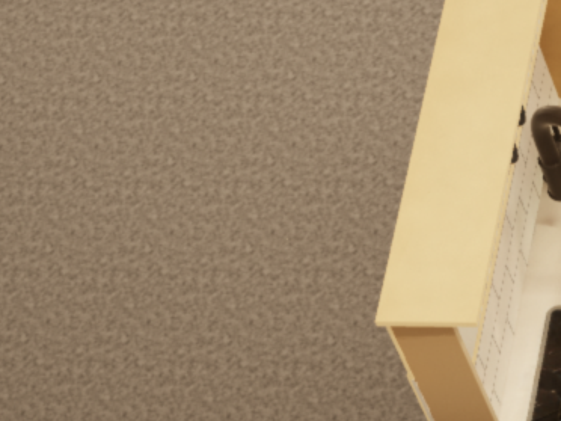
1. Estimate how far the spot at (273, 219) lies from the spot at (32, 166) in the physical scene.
Estimated: 43 cm.
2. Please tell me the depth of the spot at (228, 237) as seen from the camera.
The spot at (228, 237) sits about 547 cm away.
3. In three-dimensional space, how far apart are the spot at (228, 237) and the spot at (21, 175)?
It comes to 38 cm.
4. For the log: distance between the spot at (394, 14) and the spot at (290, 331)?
Close to 58 cm.
